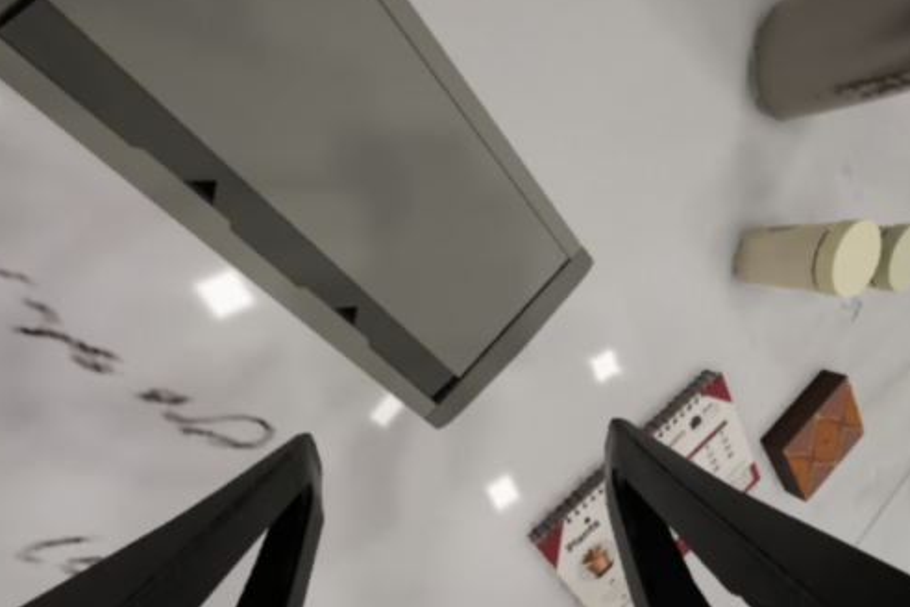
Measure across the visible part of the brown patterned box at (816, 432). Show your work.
Real span ≈ 11.1 cm
Opposite edges: (777, 477), (852, 392)
Span in the image = sqrt((852 - 777)^2 + (477 - 392)^2) = 113 px
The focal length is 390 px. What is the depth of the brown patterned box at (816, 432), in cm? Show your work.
Distance from the camera = focal length * real span / span in the image = 390 * 11.1 / 113 = 38.3 cm
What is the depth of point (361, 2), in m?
0.19
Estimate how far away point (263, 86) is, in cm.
17.9
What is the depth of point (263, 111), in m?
0.18
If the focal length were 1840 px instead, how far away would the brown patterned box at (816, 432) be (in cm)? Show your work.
Distance from the camera = focal length * real span / span in the image = 1840 * 11.1 / 113 = 180.7 cm
